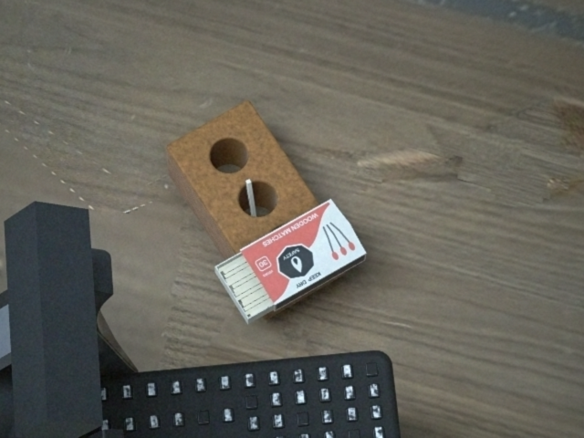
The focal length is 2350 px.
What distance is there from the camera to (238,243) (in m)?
1.218

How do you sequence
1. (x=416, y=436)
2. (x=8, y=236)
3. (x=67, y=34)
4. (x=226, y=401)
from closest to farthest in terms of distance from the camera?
(x=8, y=236) → (x=226, y=401) → (x=416, y=436) → (x=67, y=34)

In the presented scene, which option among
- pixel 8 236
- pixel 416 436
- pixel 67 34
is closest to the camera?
pixel 8 236

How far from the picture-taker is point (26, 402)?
3.005 ft

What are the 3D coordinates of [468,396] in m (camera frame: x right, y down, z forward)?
(0.093, 0.093, 1.232)

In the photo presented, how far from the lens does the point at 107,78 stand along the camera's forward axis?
1.294 metres

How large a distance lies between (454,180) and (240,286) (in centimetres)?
14.7

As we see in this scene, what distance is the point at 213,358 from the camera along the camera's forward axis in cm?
123.7

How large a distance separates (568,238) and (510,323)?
5.8 cm

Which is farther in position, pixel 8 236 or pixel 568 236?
pixel 568 236

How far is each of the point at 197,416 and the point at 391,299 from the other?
0.645ft

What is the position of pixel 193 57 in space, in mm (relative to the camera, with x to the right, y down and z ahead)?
(-54, -90, 1300)

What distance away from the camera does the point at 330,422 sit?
1.086m

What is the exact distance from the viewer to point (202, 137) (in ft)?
4.067

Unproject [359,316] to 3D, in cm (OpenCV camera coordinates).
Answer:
(3.6, 5.2, 124.7)

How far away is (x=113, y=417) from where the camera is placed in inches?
42.84

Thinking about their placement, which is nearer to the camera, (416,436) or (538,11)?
(416,436)

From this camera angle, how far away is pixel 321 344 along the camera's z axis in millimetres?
1241

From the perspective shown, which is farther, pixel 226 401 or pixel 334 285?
pixel 334 285

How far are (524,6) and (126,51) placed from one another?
22.4 centimetres

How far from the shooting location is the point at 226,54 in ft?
4.268

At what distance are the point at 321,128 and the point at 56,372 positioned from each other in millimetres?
406

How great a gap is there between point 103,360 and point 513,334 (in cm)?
26.4
